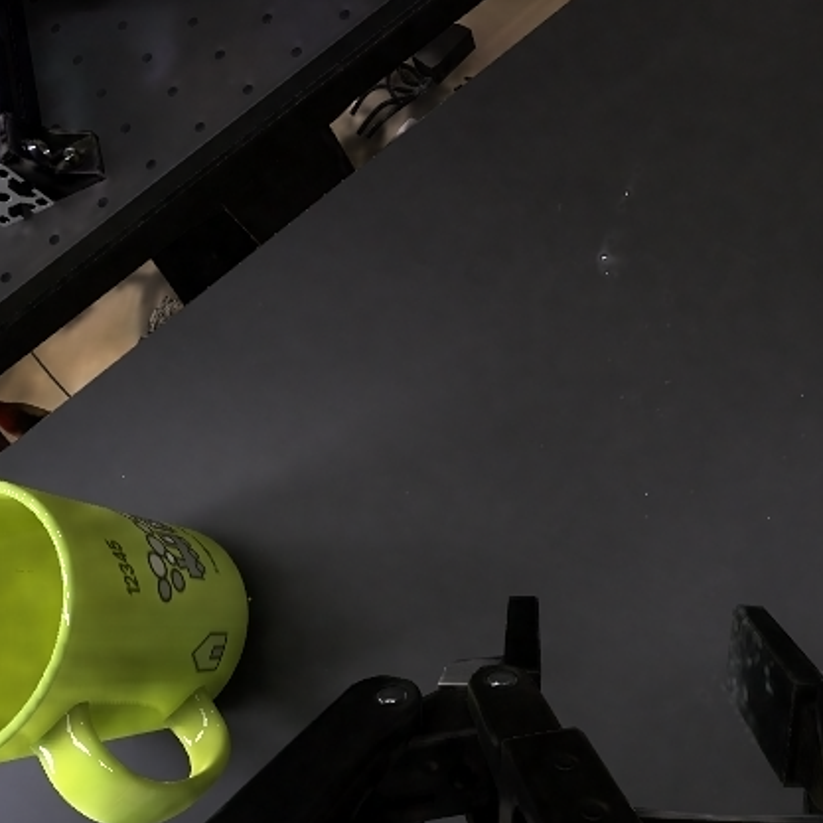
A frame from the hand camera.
What left-right and up-down translation of the end effector aligns it with the lime-green mug, leaving depth alone? Reply in plain English.
The end effector points straight at the lime-green mug after shifting 15.5 centimetres left and 1.7 centimetres down.

In a straight line, how far is pixel <227, 593> from the fingertips? Reply in plain English.
Measured from the fingertips, pixel <227, 593> is 17.6 centimetres away.

how much sideways and how much vertical for the gripper to target pixel <340, 34>
Reply in plain English.
The gripper is lined up with pixel <340, 34> once it moves 11.7 centimetres left and 21.2 centimetres up.

By how much should the gripper move forward to bring its tips level with the lime-green mug? Reply in plain English.
The fingertips would come level with the lime-green mug after a forward move of 1.7 centimetres.

